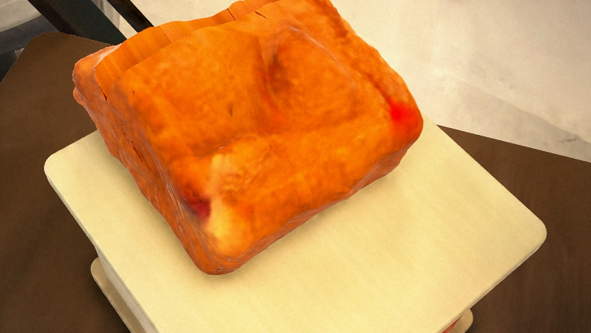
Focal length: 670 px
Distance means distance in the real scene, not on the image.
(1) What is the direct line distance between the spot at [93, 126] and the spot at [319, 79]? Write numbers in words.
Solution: Nine inches
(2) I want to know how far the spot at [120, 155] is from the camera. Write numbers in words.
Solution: Ten inches
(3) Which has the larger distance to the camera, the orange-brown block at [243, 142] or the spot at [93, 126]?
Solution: The spot at [93, 126]
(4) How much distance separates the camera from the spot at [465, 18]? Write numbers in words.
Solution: Sixty inches
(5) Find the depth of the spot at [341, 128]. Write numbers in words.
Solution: Nine inches
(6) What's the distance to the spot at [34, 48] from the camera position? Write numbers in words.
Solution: Eighteen inches
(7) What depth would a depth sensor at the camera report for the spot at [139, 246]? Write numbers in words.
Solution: Ten inches
